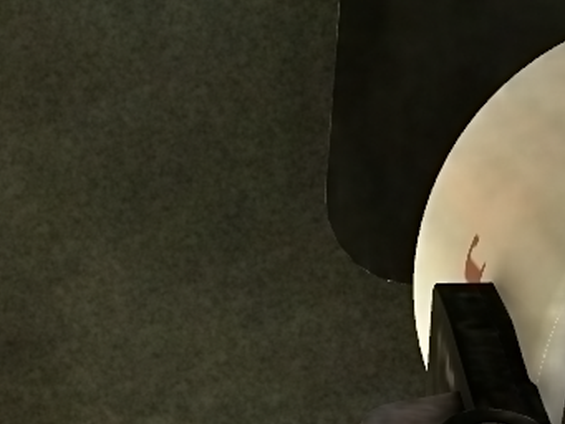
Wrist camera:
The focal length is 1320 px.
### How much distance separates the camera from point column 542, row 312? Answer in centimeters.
14.5 cm

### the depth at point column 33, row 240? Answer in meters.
1.083 m

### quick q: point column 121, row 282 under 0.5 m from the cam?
nope

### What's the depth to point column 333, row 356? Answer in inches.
42.8 in

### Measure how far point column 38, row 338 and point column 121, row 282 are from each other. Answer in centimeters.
8.5 cm

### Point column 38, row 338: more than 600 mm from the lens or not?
yep

